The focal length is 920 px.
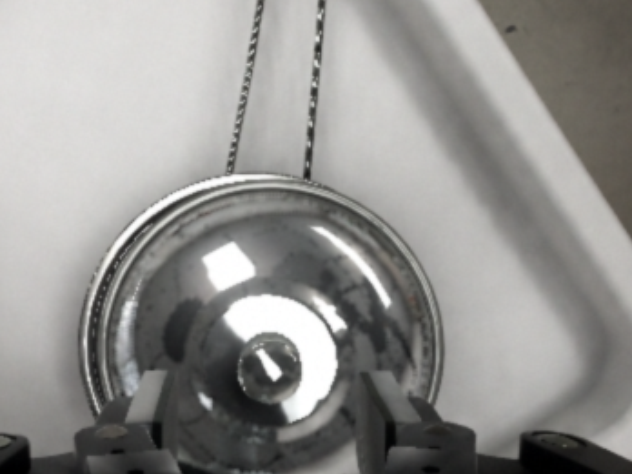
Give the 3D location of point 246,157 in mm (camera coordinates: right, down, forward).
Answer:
(-21, -24, 274)

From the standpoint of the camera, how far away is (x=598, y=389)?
28.4 cm

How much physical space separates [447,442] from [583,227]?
12.5cm

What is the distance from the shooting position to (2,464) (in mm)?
135

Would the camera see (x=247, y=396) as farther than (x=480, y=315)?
No

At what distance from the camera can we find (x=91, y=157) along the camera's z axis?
0.27 meters

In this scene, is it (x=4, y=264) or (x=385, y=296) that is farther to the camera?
(x=4, y=264)

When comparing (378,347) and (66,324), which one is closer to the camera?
(378,347)

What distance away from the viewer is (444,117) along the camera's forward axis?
0.910 ft

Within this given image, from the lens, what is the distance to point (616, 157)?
104.1cm

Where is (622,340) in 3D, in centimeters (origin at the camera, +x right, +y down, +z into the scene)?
(8.9, 3.0, 27.7)

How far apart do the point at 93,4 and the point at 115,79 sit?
2.2 centimetres

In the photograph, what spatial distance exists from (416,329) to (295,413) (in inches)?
1.54

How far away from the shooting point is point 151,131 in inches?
10.68

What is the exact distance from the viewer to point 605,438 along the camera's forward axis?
26.8cm

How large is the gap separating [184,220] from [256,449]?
0.210 feet

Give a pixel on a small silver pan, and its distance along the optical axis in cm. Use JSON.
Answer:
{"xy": [88, 347], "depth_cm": 25.1}

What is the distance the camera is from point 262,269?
9.47 inches
